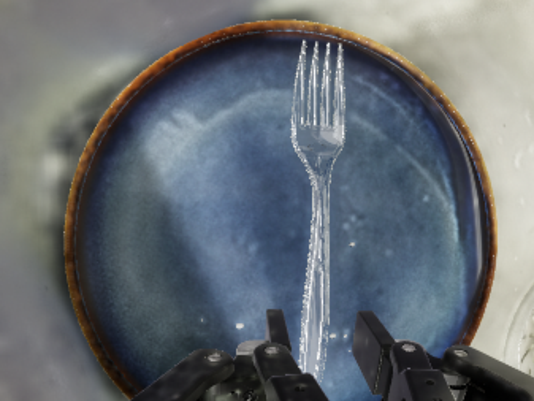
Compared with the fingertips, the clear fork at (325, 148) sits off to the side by 0.006 meters to the right.
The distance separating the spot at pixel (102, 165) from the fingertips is 0.127 meters.
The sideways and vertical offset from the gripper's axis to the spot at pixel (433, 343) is 0.067 meters to the right and 0.018 meters down.
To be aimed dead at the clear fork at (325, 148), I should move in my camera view up.
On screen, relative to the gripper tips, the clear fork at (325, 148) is higher.
